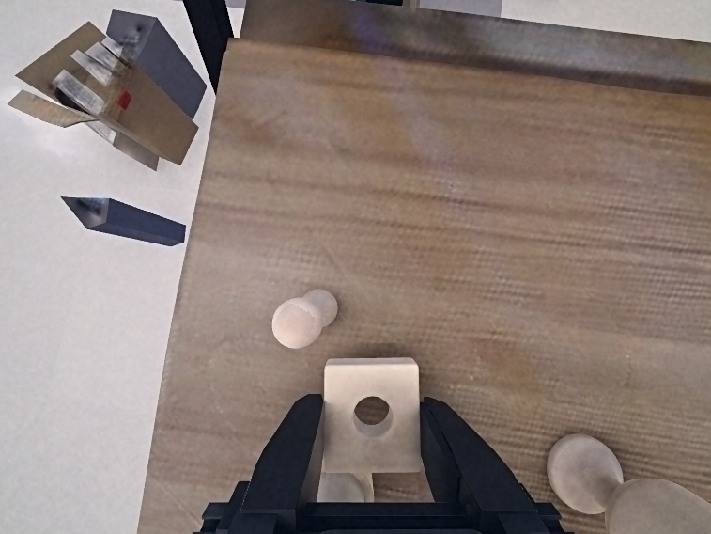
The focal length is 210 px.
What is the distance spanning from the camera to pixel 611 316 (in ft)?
0.459

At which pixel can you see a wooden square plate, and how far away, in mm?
(361,451), 91 mm

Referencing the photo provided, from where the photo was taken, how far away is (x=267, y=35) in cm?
15.7

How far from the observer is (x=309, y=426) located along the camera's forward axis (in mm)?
78

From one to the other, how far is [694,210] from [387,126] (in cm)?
22.1

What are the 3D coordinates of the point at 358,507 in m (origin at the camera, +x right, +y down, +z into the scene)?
(0.001, 0.069, 0.060)

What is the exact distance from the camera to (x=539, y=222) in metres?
0.145

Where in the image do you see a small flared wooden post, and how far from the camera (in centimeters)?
[308, 317], 7.8 centimeters

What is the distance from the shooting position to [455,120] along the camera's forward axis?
5.91 inches

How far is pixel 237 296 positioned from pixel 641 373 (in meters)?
0.268

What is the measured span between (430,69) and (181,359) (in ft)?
0.866

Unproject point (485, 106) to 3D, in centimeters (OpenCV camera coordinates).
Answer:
(9.3, -11.5, 15.1)

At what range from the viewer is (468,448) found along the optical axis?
6.9cm

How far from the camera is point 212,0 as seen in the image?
5.33 inches

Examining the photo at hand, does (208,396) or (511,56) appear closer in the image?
(208,396)

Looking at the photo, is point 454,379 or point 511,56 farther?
point 511,56

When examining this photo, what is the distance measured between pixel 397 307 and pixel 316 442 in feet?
0.274

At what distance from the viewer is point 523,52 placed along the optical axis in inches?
6.26
